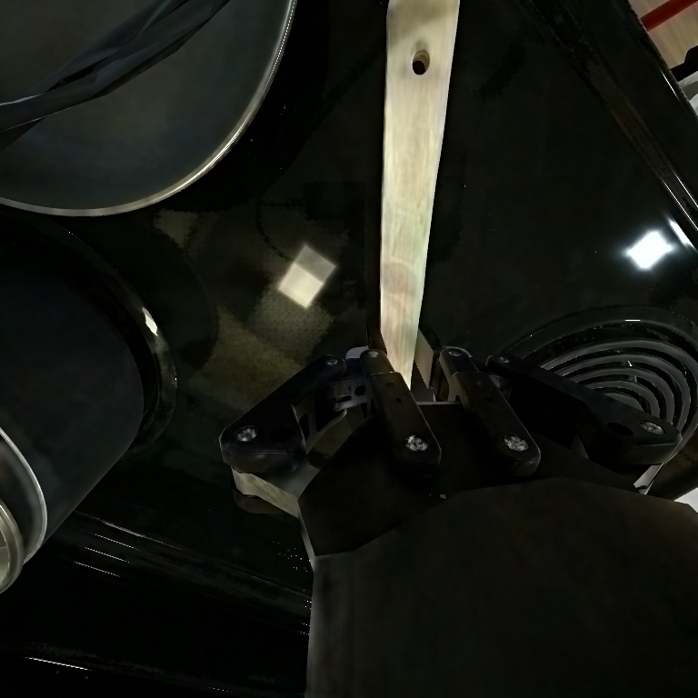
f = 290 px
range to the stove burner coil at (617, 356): 9 in
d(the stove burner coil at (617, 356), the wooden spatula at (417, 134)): 9 in
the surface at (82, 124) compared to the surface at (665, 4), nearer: the surface at (82, 124)
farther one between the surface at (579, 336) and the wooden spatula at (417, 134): the surface at (579, 336)
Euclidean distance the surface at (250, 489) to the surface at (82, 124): 8 in
